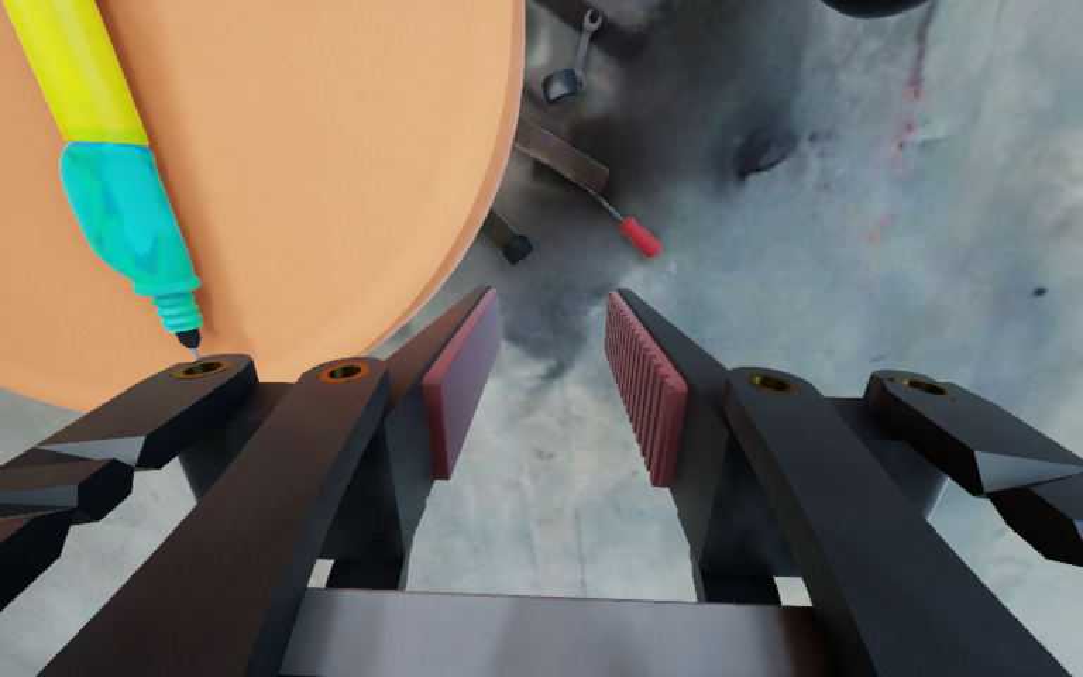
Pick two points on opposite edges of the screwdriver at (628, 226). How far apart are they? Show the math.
Physical size ≈ 13.0 cm
Edge pixels: (595, 193), (656, 254)
Size in the image = sqrt((656 - 595)^2 + (254 - 193)^2) = 86 px
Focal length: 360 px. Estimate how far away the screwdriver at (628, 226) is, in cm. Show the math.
Distance from the camera = focal length * physical size / size in the image = 360 * 13.0 / 86 = 54.4 cm
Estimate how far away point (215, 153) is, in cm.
11.3
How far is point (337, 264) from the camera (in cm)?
12.9
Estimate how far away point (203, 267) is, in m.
0.13
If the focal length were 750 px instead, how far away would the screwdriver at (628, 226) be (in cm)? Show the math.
Distance from the camera = focal length * physical size / size in the image = 750 * 13.0 / 86 = 113.4 cm
